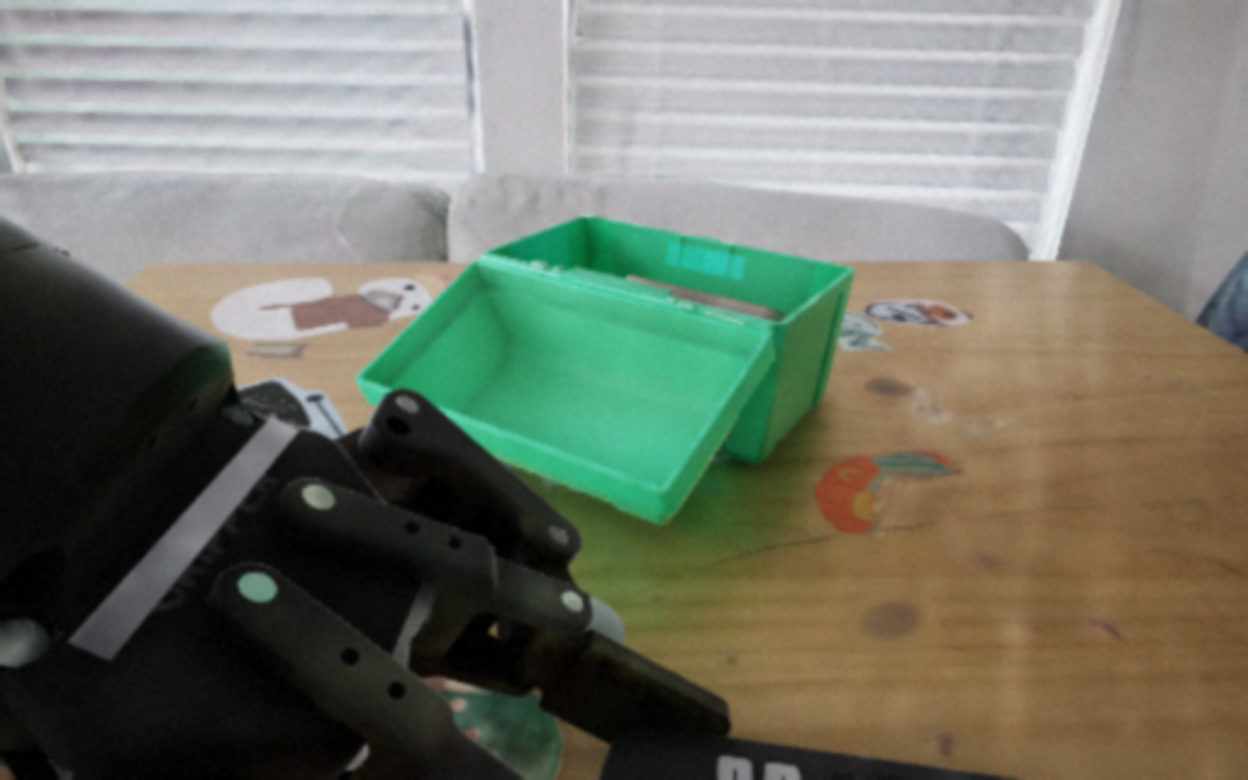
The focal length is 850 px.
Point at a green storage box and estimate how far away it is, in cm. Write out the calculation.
Location: (542, 315)
Edge pixels: (420, 312), (809, 409)
Size in pixels = sqrt((809 - 420)^2 + (409 - 312)^2) = 401 px
Actual size: about 16.4 cm
Depth = focal length * actual size / size in pixels = 850 * 16.4 / 401 = 34.8 cm
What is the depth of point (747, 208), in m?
1.32
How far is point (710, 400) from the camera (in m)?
0.32
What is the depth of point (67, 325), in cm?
12.5
